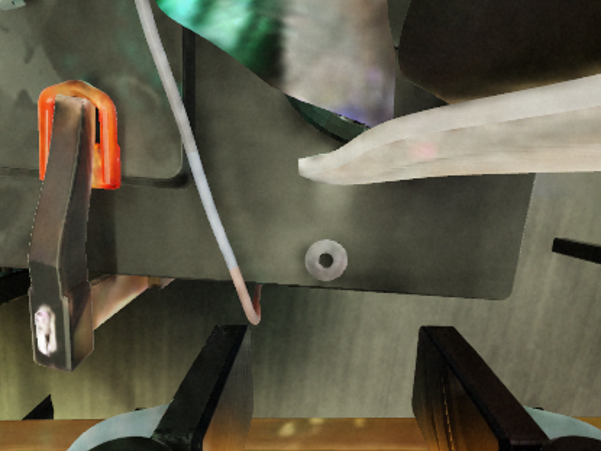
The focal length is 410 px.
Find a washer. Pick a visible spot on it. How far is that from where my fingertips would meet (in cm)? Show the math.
Where the fingertips would meet: at (332, 366), depth ≈ 9.1 cm
Washer: at (325, 274), depth ≈ 19.1 cm
Forward = object depth − fingertip depth = 19.1 − 9.1 = 10.0 cm
Right of the fingertips ≈ 0.3 cm
Down from the fingertips ≈ -2.3 cm
Total distance = √(forward² + right² + down²) = √(10.0² + 0.3² + (-2.3)²) = 10.3 cm
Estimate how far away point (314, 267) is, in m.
0.19
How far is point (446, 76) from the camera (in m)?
0.06
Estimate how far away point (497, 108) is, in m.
0.06
